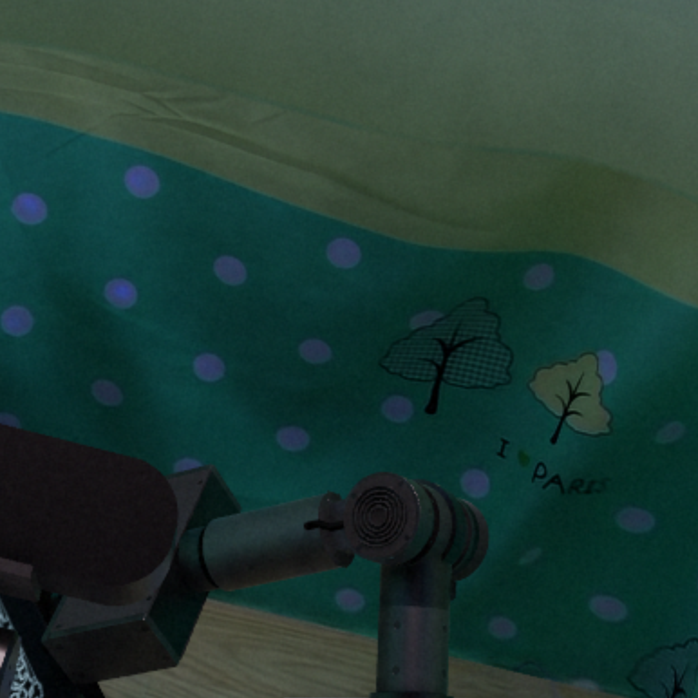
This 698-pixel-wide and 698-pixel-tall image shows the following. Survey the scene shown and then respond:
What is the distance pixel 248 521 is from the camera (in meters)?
1.128

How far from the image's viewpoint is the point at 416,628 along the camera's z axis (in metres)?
1.099

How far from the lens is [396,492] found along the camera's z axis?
3.577 feet

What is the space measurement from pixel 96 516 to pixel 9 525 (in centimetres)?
2.7

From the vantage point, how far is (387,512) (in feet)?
3.581

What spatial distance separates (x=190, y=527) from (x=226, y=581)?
0.053 metres

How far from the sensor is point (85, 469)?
56.6 cm

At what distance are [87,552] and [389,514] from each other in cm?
54.6

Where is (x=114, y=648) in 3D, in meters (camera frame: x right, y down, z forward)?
(-0.149, 0.190, 1.121)

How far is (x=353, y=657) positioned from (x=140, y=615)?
1.515ft

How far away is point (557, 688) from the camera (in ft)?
5.114

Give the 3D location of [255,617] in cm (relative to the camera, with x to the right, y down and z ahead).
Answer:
(-8.1, 23.4, 154.2)

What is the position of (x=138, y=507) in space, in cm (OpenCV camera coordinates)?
(-6.7, 5.0, 56.5)

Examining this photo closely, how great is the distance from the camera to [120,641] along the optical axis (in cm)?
111.6

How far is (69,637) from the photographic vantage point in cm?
112.5

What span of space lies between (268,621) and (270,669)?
0.054 m

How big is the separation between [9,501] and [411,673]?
1.876ft

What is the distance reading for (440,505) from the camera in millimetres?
1112
